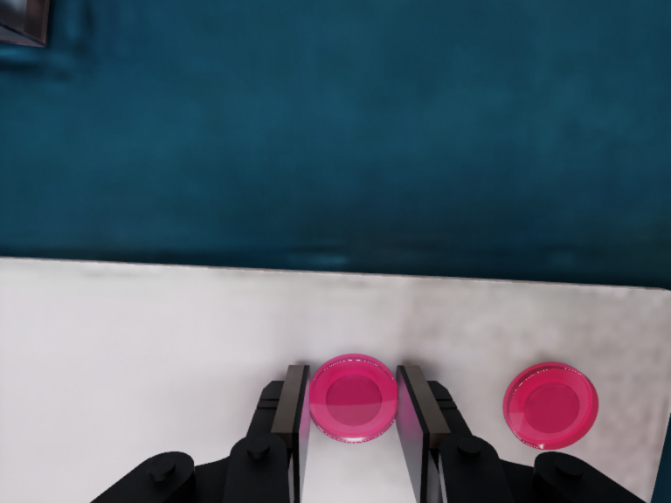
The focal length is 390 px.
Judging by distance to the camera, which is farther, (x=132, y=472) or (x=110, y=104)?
(x=110, y=104)

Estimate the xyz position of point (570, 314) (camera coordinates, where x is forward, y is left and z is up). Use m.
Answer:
(0.127, -0.077, -0.021)

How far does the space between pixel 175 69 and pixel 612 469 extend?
19.8 centimetres

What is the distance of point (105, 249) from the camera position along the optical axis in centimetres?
12.5

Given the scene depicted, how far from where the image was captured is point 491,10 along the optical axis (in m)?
0.114

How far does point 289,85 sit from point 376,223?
0.164 ft

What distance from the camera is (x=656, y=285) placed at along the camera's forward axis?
129 millimetres

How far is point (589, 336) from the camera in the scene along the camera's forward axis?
128 mm

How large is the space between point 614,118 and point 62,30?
0.168 meters

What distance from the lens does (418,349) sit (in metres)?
0.129

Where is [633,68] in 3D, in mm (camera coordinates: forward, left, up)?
(117, -90, 55)

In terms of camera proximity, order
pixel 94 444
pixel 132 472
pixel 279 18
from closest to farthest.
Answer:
pixel 132 472, pixel 279 18, pixel 94 444

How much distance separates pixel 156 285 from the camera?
0.406 feet

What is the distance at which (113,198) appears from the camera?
12.2cm

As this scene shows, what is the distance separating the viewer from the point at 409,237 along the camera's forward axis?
0.412ft

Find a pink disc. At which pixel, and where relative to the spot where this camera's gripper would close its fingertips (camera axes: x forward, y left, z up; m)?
(345, 392), offset (0.000, 0.003, 0.003)

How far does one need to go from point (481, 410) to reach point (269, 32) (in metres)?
0.139

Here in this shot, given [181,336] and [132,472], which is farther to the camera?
[181,336]
